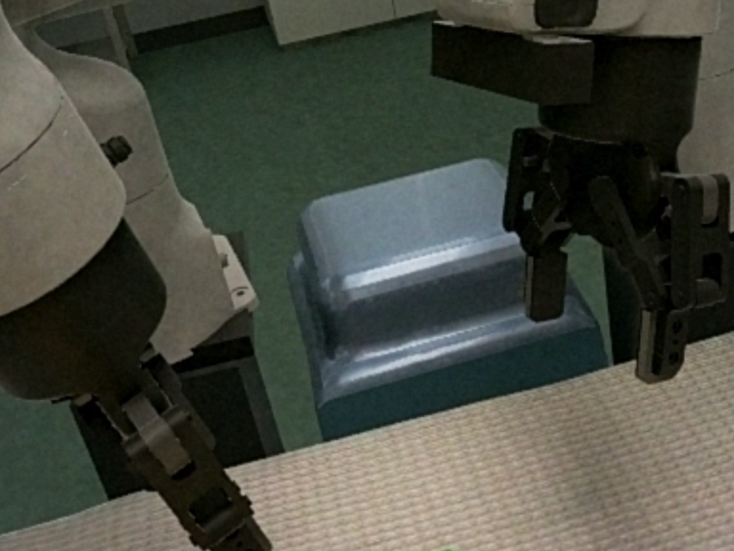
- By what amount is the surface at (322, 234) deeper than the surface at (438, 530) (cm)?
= 33.7
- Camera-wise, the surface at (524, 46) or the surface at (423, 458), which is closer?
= surface at (524, 46)
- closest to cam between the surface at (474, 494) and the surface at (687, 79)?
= surface at (687, 79)
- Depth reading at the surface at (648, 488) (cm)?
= 68.3
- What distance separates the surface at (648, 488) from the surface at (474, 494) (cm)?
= 11.4
